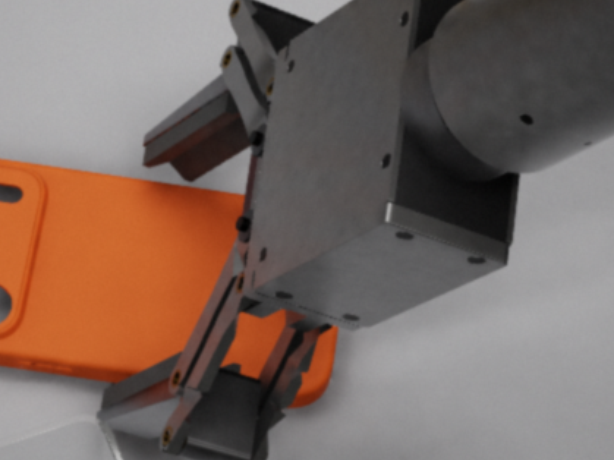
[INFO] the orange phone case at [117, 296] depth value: 33 inches
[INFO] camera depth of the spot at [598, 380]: 34 inches
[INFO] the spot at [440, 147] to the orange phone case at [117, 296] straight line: 8 inches
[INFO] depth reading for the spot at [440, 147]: 26 inches
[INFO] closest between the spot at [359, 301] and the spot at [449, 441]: The spot at [359, 301]
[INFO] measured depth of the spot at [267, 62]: 31 inches
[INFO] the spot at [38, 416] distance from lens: 33 inches
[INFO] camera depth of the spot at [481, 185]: 27 inches
